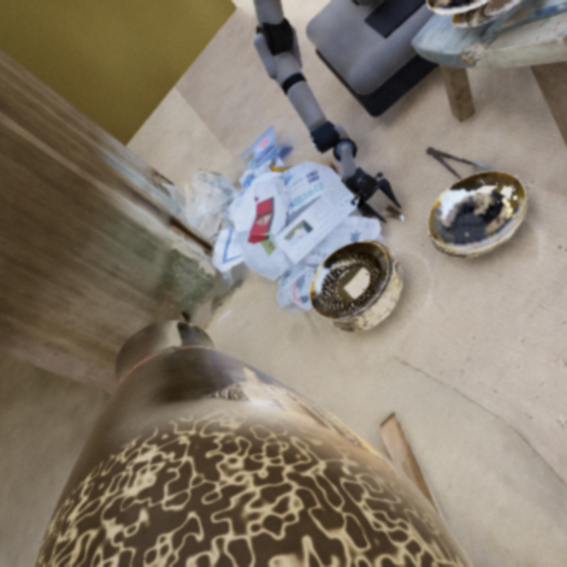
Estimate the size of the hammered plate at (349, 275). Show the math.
True size ≈ 20.8 cm
Edges: (316, 313), (381, 248)
Apparent size = √((381 - 316)² + (313 - 248)²) = 92 px
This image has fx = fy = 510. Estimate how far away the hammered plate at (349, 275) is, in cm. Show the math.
Depth = focal length × true size / apparent size = 510 × 20.8 / 92 = 115.3 cm
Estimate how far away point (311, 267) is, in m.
1.383
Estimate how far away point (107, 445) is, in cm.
74.1
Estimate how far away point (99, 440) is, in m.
0.787
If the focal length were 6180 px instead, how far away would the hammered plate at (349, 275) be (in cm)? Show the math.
Depth = focal length × true size / apparent size = 6180 × 20.8 / 92 = 1397.2 cm
